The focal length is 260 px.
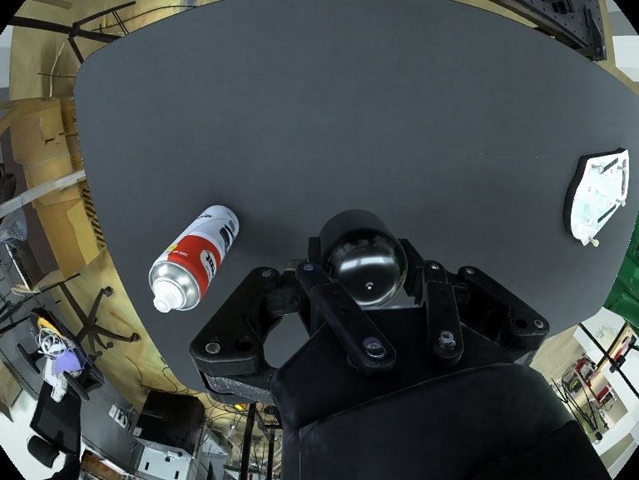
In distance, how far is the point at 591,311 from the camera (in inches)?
19.07

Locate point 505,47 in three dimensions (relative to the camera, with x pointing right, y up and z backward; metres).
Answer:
(0.255, 0.263, -0.224)

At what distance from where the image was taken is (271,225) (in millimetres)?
326

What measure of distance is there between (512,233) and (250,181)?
405mm

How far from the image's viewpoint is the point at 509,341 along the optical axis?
0.078m

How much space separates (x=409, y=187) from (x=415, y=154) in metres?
0.042

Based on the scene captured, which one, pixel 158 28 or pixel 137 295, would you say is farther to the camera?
pixel 137 295

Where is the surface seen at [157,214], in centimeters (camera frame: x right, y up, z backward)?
(-22.2, 3.5, -31.1)

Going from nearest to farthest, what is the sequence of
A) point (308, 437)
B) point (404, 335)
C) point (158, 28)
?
point (308, 437), point (404, 335), point (158, 28)

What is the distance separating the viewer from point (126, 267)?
34.4cm

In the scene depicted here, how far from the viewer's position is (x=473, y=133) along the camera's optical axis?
281mm

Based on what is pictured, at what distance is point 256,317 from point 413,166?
27.3cm

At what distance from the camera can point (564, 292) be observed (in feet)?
1.388

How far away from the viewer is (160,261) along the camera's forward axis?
0.605 feet

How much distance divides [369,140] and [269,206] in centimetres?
14.4

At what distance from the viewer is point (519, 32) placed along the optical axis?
8.25 inches

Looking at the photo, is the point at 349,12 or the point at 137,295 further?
the point at 137,295
